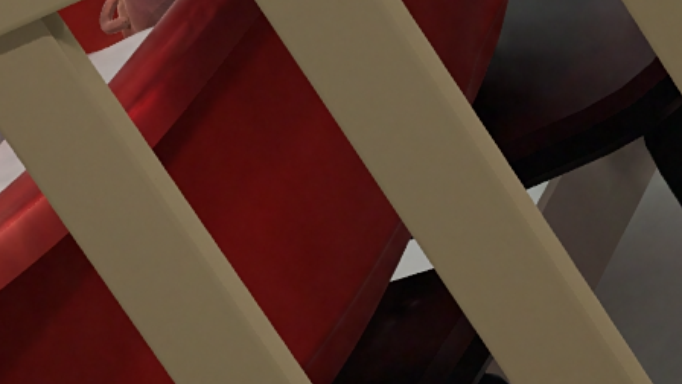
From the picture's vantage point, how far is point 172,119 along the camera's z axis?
1949 millimetres

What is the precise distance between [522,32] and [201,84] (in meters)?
0.43

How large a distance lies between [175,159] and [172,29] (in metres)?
0.06

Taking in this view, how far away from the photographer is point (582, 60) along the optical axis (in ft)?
7.52

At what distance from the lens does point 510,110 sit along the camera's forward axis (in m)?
2.29

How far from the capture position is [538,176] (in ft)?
7.40

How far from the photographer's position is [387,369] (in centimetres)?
211.4

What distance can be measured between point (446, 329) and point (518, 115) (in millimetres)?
196

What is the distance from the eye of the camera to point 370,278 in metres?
2.12

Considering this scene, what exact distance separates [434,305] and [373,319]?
0.04 m

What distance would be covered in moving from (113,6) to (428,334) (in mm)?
377

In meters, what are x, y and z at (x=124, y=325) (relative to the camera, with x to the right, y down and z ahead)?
(-0.088, 0.054, 1.985)

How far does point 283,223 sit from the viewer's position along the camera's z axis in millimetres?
2042

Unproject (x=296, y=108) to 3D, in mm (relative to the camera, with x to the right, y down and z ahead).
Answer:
(-19, -35, 2063)

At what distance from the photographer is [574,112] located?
2244mm

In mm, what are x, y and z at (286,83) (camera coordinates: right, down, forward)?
(-23, -46, 2062)

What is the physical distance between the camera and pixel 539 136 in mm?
2250
